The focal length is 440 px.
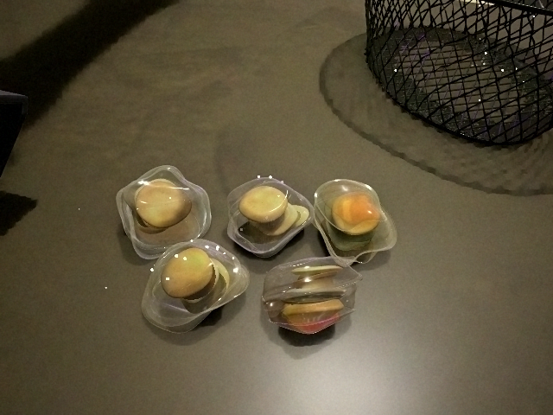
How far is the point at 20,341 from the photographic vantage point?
201mm

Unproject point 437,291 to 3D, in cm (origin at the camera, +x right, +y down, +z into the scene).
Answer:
(8.1, 4.3, 22.0)

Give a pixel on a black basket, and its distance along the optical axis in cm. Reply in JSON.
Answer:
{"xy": [510, 131], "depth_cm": 29.7}

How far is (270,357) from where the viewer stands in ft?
0.648

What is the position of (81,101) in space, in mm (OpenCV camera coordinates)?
(-141, -77, 316)

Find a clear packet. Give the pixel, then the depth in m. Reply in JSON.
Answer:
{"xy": [365, 228], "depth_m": 0.214}

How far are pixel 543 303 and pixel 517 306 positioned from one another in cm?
1.4

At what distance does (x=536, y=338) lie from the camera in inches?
8.08

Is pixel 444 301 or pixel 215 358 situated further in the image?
pixel 444 301

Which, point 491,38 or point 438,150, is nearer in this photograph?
point 438,150

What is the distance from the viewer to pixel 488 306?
0.216 metres

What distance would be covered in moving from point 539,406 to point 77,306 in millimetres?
214

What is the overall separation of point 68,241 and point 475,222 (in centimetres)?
22.8

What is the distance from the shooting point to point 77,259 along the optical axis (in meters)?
0.230

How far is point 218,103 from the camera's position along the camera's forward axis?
1.041 feet

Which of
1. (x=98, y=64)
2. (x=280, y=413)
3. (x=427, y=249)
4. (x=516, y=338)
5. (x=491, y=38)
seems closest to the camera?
(x=280, y=413)

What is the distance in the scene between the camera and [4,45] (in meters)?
0.364

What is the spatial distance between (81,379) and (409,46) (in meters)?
0.338

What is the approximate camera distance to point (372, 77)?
1.120 feet
